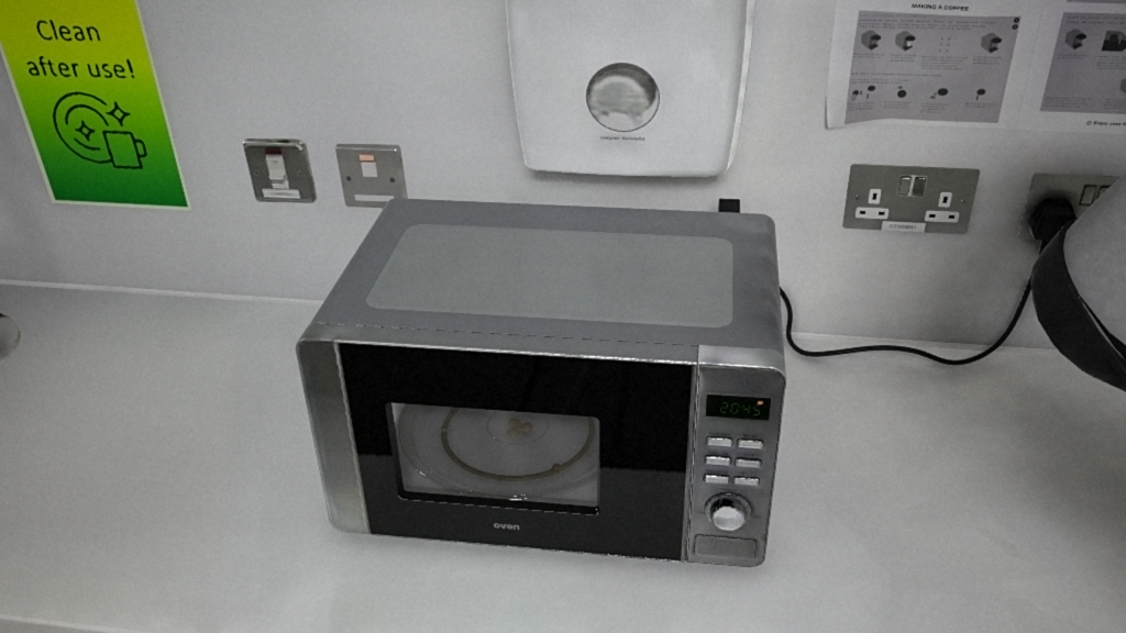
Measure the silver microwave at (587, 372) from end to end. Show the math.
Physical size ≈ 43.8 cm
Edge pixels: (295, 352), (786, 386)
Size in pixels = √((786 - 295)² + (386 - 352)²) = 492 px
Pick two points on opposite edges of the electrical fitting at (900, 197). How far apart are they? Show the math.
Physical size ≈ 14.5 cm
Edge pixels: (846, 195), (973, 201)
Size in pixels = √((973 - 846)² + (201 - 195)²) = 127 px
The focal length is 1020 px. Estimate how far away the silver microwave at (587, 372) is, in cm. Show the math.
Depth = focal length · physical size / size in pixels = 1020 · 43.8 / 492 = 90.8 cm
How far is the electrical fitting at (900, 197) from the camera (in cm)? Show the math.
Depth = focal length · physical size / size in pixels = 1020 · 14.5 / 127 = 116.5 cm
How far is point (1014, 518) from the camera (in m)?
1.06
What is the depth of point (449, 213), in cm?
112.4
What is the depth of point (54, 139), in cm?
136.9
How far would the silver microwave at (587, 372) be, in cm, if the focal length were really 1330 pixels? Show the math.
Depth = focal length · physical size / size in pixels = 1330 · 43.8 / 492 = 118.4 cm
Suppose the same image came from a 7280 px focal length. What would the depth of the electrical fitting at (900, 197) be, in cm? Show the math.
Depth = focal length · physical size / size in pixels = 7280 · 14.5 / 127 = 831.2 cm
